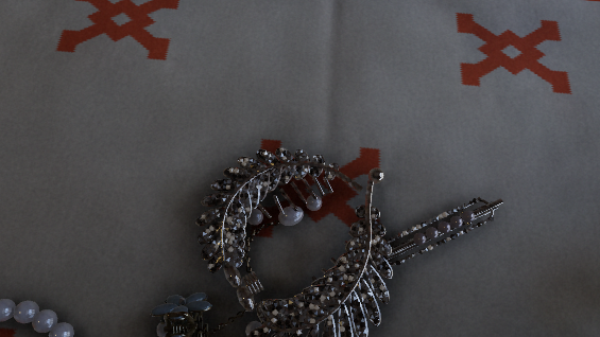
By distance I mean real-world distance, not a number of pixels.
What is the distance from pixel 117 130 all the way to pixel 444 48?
0.146 meters

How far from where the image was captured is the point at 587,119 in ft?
0.588

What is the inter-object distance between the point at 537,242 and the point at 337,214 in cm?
7.6

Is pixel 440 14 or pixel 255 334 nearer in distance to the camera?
pixel 255 334

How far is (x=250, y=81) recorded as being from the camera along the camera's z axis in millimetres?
183

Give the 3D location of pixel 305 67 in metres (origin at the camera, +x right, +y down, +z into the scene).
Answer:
(0.002, -0.044, 0.186)

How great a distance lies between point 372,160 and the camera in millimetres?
170

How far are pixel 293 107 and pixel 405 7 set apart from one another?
76mm

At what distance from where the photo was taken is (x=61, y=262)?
6.00 inches

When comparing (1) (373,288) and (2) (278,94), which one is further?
(2) (278,94)

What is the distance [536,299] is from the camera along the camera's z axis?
0.494 feet

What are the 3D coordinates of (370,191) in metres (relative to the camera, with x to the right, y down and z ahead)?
(0.025, 0.008, 0.153)

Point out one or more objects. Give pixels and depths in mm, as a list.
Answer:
- hair pin (428,234): 152 mm

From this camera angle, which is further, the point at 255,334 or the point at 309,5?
the point at 309,5

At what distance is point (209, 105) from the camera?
7.01 inches

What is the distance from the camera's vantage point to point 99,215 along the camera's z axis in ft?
0.522

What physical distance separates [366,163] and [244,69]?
67mm

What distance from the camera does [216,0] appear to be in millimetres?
200
